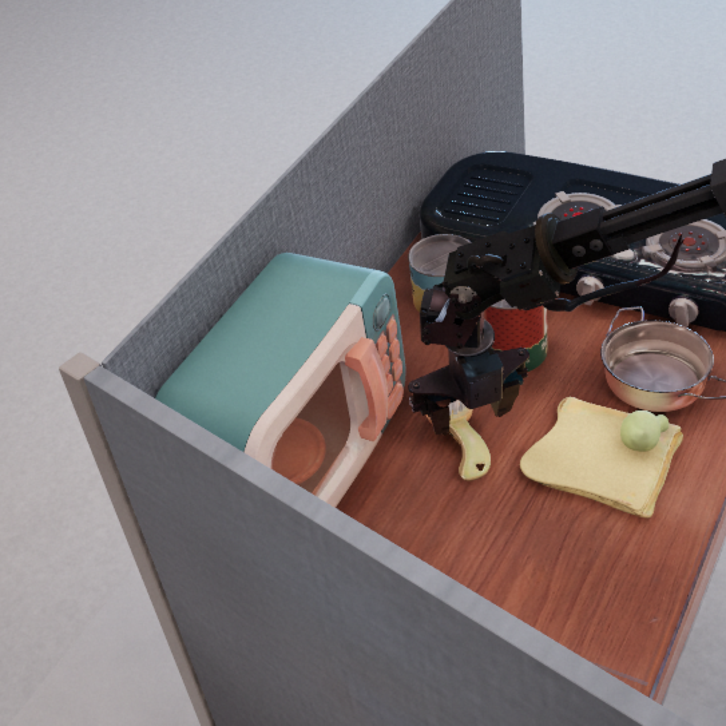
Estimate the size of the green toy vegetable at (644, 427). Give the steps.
Actual size ≈ 3.4 cm
Opposite edges: (638, 451), (648, 412)
Size in the image = √((648 - 638)² + (451 - 412)²) = 40 px
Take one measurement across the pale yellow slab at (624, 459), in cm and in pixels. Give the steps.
Actual size ≈ 10.6 cm
Opposite edges: (546, 434), (667, 474)
Size in the image = √((667 - 546)² + (474 - 434)²) = 127 px
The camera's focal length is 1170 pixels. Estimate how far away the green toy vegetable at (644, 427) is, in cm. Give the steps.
Distance from the camera = focal length × actual size / size in the image = 1170 × 3.4 / 40 = 99.5 cm
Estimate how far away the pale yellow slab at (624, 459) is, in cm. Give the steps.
Distance from the camera = focal length × actual size / size in the image = 1170 × 10.6 / 127 = 97.7 cm
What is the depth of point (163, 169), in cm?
273.3
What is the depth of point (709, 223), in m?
1.137
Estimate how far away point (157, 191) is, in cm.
266.4
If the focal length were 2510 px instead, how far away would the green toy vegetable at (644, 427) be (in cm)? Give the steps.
Distance from the camera = focal length × actual size / size in the image = 2510 × 3.4 / 40 = 213.3 cm
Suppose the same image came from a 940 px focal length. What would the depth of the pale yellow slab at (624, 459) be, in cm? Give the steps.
Distance from the camera = focal length × actual size / size in the image = 940 × 10.6 / 127 = 78.5 cm
